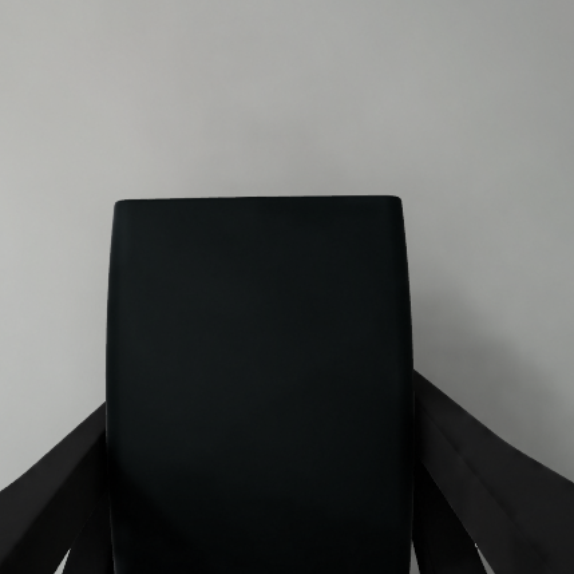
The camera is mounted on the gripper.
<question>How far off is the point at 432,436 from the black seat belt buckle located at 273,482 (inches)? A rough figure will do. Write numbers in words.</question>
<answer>one inch</answer>
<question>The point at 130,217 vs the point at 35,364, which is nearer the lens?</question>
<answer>the point at 130,217</answer>
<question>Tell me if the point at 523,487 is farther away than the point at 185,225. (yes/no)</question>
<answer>no</answer>
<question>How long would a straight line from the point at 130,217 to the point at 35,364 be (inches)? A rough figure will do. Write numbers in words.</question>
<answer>four inches</answer>
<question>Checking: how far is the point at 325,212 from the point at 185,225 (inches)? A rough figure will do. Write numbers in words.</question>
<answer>one inch</answer>
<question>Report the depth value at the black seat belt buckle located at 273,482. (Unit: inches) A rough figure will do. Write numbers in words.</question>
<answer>four inches</answer>
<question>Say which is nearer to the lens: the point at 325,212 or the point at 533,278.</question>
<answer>the point at 325,212</answer>
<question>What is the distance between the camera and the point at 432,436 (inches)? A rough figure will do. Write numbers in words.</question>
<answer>three inches</answer>
